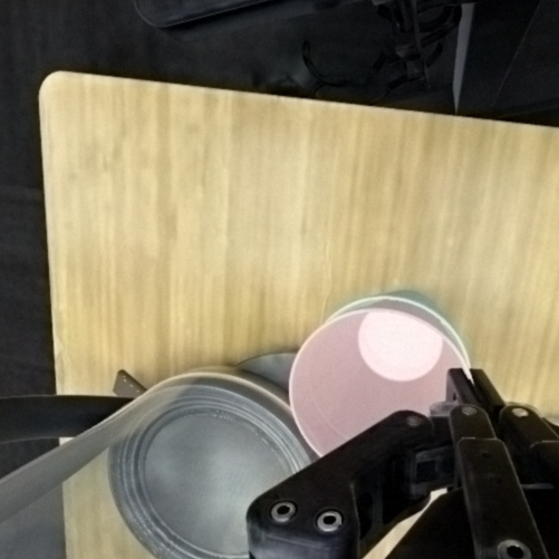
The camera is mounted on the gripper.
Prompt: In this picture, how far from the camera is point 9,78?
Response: 1335 mm

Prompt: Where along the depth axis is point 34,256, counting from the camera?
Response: 1407 mm

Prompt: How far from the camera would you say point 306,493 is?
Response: 83 mm

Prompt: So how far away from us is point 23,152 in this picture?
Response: 1357 mm

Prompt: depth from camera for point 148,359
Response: 330 mm

